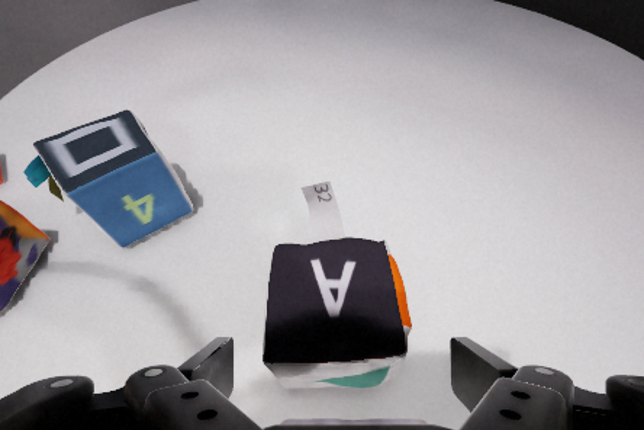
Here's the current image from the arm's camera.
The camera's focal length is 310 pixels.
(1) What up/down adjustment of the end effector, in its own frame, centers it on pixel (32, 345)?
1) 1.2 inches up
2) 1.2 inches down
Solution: 2) 1.2 inches down
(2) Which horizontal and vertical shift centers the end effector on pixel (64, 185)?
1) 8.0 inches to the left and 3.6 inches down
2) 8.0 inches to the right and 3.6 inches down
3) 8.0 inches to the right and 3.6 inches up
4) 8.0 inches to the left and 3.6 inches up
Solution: 4) 8.0 inches to the left and 3.6 inches up
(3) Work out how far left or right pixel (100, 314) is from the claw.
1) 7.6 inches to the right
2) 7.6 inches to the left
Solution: 2) 7.6 inches to the left
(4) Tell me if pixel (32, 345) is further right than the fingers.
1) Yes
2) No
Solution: 2) No
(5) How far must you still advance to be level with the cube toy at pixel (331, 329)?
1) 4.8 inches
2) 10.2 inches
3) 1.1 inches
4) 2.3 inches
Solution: 3) 1.1 inches
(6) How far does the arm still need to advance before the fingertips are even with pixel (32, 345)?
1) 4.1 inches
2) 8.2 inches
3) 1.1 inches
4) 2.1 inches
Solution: 1) 4.1 inches
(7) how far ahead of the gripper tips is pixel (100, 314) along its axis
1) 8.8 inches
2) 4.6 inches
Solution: 2) 4.6 inches
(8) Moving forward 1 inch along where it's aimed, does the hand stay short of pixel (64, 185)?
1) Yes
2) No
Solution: 1) Yes
